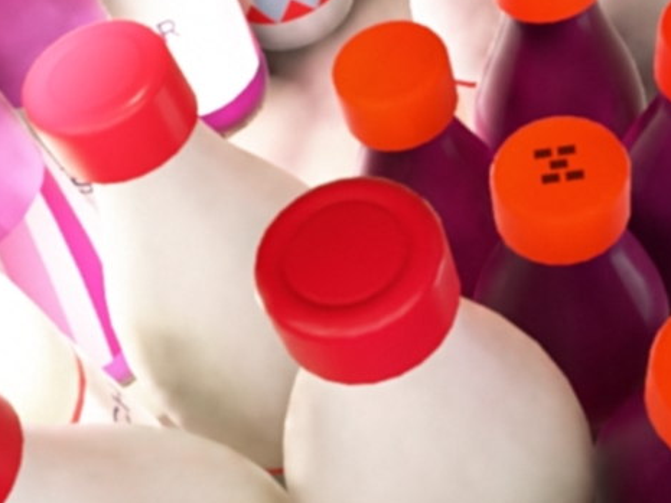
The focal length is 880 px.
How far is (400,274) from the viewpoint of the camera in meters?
0.121

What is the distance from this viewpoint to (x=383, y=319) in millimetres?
117

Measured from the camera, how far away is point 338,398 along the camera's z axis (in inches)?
5.54

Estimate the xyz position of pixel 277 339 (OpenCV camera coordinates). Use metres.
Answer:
(-0.013, 0.020, 0.196)

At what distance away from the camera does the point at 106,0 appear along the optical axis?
0.385 metres

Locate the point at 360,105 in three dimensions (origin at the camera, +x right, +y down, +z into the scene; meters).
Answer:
(0.006, -0.034, 0.211)

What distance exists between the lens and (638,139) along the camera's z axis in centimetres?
23.3

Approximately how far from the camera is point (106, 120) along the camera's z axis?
0.512ft

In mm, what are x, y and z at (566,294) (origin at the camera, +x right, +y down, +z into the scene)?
(54, 10, 202)

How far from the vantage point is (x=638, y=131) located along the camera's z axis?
234 mm

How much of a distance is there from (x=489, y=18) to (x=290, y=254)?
0.669ft

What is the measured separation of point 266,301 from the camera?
0.407 feet

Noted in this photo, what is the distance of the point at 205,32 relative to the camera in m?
0.410
